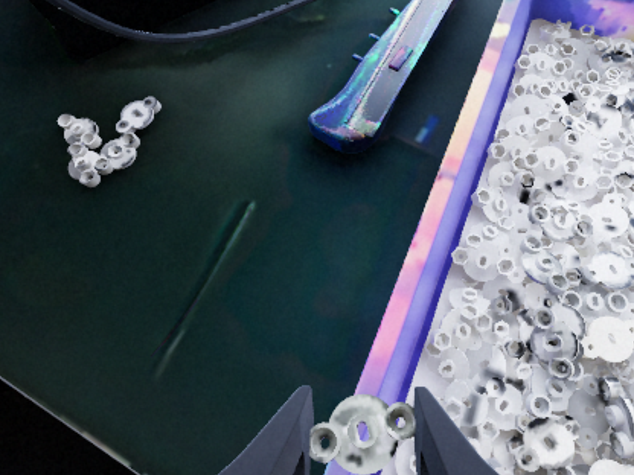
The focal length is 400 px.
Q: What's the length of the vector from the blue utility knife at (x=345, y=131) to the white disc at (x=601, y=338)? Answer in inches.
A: about 6.2 in
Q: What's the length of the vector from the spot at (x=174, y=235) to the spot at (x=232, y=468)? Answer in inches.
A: about 7.0 in
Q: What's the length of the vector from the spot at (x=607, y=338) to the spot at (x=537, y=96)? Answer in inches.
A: about 5.0 in
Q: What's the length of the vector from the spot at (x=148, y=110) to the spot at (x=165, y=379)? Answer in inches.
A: about 6.0 in
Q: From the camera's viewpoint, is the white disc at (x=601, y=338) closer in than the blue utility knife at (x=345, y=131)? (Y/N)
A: Y
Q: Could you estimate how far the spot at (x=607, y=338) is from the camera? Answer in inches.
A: about 6.1 in
